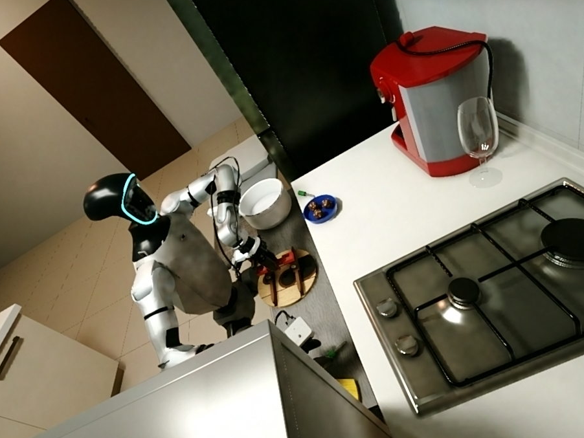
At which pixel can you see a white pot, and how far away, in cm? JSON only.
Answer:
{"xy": [269, 195], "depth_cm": 128.1}

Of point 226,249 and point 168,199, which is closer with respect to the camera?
point 168,199

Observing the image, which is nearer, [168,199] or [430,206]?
[430,206]

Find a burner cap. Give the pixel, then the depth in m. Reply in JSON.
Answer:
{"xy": [460, 292], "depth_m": 0.596}

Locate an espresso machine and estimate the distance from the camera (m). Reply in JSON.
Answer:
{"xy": [412, 70], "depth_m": 0.693}

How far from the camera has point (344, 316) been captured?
70.9cm

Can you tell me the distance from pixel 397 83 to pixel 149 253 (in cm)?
69.8

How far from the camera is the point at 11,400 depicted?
1.436 m

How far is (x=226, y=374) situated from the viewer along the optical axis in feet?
1.163

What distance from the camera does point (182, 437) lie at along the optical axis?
1.085ft

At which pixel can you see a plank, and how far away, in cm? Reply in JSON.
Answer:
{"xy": [285, 297], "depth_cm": 93.2}

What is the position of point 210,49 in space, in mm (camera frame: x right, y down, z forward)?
(-248, -512, 943)

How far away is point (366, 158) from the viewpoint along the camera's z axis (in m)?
1.034

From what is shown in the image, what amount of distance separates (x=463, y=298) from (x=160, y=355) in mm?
609

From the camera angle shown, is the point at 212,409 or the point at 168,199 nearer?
the point at 212,409

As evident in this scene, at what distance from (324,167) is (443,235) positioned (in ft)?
1.616

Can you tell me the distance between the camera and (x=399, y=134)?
95.9cm

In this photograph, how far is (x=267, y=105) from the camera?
1088mm

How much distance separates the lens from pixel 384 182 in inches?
36.36

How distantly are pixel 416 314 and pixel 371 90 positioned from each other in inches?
32.34

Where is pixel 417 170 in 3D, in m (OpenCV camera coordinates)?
(0.341, -0.134, 0.893)

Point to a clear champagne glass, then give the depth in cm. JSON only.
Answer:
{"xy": [472, 131], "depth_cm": 65.7}
